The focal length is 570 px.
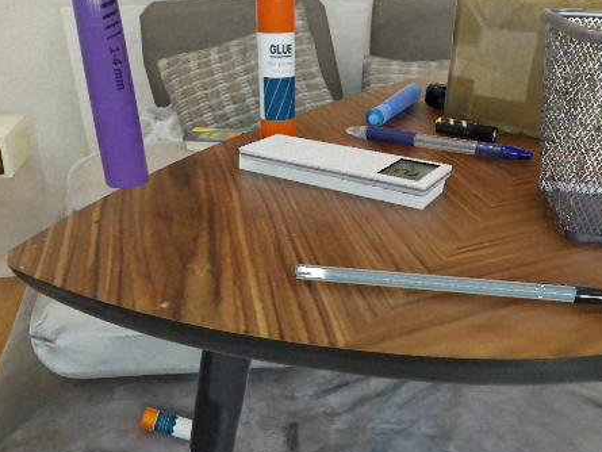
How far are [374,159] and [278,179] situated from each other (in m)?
0.063

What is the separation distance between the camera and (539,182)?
332 mm

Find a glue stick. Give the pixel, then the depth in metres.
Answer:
(282, 104), 0.429 metres

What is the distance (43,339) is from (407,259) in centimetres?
68.0

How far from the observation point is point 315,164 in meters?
0.344

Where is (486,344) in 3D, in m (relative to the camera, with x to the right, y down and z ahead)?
(0.069, 0.044, 0.205)

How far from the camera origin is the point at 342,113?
533mm

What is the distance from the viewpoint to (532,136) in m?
0.448

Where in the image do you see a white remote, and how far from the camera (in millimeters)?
(272, 148), 374 millimeters

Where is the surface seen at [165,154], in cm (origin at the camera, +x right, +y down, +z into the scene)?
(-24.6, -12.9, 107.0)

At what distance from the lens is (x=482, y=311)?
0.737 feet

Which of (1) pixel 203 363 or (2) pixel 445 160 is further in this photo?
(2) pixel 445 160

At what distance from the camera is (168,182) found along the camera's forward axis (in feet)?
1.194

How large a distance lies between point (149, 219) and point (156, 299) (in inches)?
3.31

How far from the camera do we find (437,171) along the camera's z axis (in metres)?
0.332

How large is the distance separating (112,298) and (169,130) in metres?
1.625

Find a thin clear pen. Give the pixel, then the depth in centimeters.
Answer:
(482, 286), 22.9 centimeters

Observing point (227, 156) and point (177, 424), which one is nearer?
point (227, 156)

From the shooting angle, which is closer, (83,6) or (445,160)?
(83,6)

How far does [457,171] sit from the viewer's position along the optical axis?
38.3 cm
